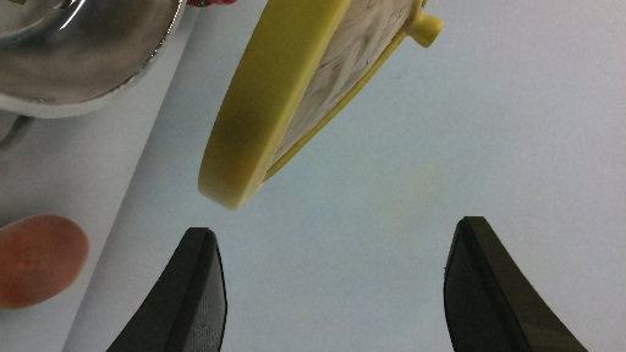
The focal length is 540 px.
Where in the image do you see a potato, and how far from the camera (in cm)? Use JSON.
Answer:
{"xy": [33, 241], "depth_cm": 36.9}

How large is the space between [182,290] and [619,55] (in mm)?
490

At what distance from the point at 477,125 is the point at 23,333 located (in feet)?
1.38

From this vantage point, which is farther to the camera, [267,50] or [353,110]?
[353,110]

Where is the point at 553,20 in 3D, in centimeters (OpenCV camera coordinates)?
(22.0, -14.3, 49.5)

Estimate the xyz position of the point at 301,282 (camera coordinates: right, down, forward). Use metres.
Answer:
(-0.010, 0.092, 0.465)

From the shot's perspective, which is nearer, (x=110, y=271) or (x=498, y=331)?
(x=498, y=331)

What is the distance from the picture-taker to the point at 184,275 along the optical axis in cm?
9.8

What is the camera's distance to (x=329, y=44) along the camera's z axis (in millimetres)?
151

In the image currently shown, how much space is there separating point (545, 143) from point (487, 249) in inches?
15.54

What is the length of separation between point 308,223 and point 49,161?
0.22 m

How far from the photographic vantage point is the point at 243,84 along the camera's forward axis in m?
0.15

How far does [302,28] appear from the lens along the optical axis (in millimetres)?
134

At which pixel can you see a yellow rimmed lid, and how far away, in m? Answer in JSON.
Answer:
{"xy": [281, 65], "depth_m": 0.139}

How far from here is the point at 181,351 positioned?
3.35 inches

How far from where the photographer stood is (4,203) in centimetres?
39.6

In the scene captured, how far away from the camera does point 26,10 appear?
0.38 meters

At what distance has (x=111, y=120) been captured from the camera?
488mm

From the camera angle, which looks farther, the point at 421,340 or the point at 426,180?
the point at 426,180
